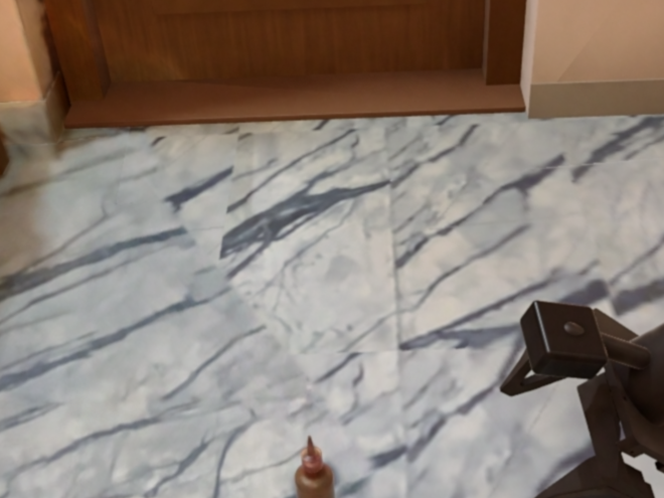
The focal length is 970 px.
**Distance of the brown bottle at (321, 483) from the lens? Report lengths in m.**
1.1

**Is the spot at pixel (180, 85) nearer to the camera than the spot at pixel (636, 448), or the other way round?**
spot at pixel (636, 448)

**How far does the spot at pixel (233, 43) lie from the point of view of this shot? Report lengths in m.**
2.0

**What's the camera depth reading for the spot at pixel (171, 13)? Report lengths in m.**
1.9

